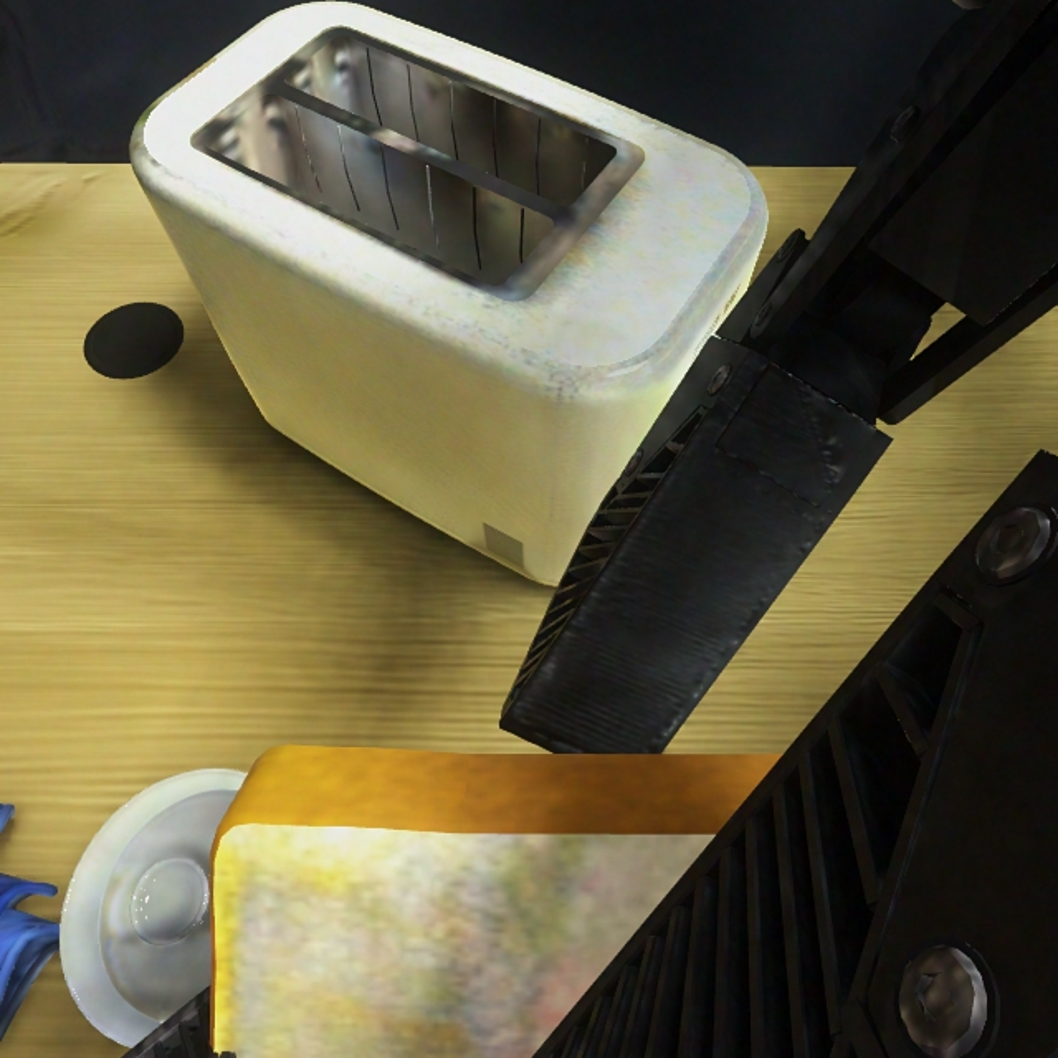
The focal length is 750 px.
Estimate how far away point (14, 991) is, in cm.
29.3
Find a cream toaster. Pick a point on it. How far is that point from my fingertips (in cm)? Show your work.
Where the fingertips would meet: at (548, 938), depth: about 13.1 cm
Cream toaster: at (468, 233), depth: about 28.7 cm
Ahead = object depth - fingertip depth = 28.7 - 13.1 = 15.6 cm
Right of the fingertips: about -2.6 cm
Down from the fingertips: about -18.4 cm
Total distance = sqrt(ahead^2 + right^2 + down^2) = sqrt(15.6^2 + (-2.6)^2 + (-18.4)^2) = 24.3 cm
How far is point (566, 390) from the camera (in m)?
0.228
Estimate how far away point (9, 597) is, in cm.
37.0
